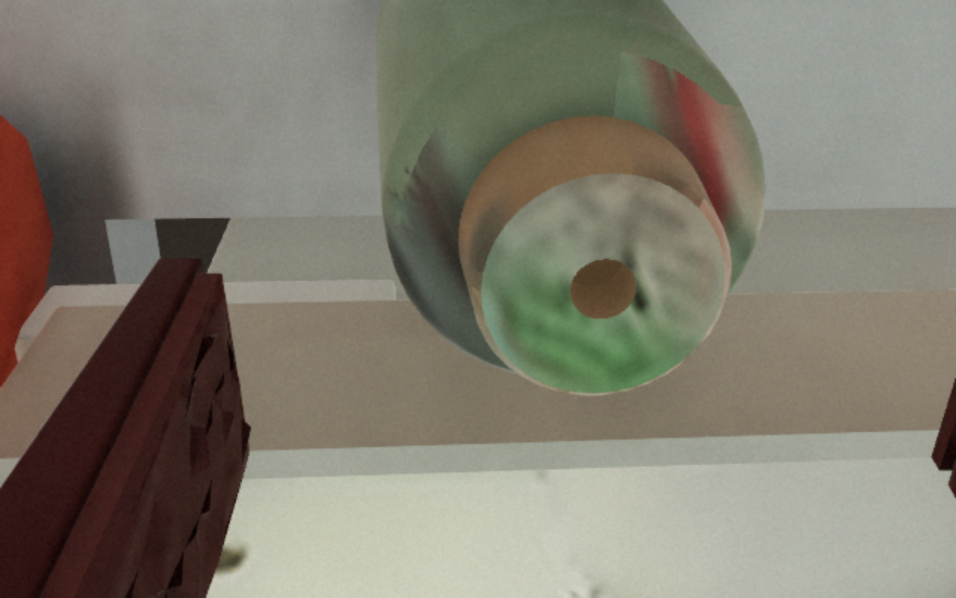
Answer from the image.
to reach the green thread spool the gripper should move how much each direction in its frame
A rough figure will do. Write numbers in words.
right zero centimetres, up one centimetre and forward two centimetres
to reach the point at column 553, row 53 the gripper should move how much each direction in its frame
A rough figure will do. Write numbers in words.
left zero centimetres, up two centimetres and forward three centimetres
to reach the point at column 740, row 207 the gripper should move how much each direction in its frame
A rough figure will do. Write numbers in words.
right two centimetres, up zero centimetres and forward three centimetres
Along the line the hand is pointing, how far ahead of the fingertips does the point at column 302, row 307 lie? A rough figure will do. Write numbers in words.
nine centimetres
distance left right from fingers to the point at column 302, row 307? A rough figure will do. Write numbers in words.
left five centimetres
